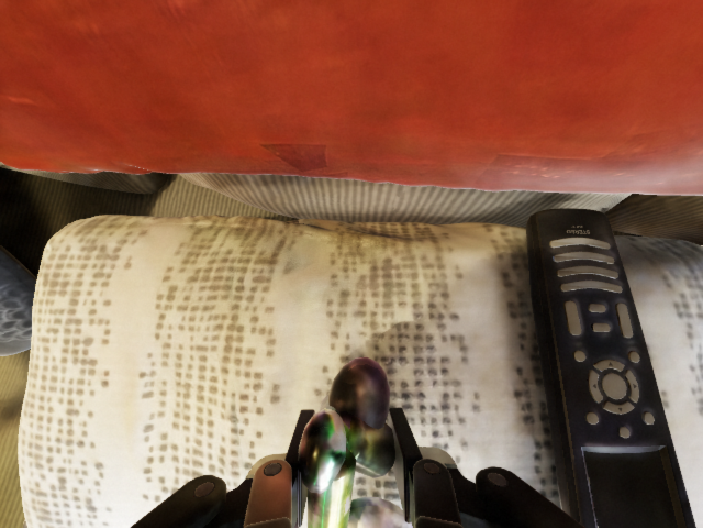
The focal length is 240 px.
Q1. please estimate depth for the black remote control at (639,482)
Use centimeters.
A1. 12.5 cm.

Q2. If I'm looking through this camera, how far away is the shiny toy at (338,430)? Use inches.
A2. 3.4 in.

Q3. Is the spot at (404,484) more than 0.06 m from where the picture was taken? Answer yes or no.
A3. Yes.

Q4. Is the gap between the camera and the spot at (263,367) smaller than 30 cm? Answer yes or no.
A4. Yes.

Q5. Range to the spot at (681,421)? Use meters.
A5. 0.150 m.

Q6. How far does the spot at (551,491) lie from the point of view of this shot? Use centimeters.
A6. 14.0 cm.

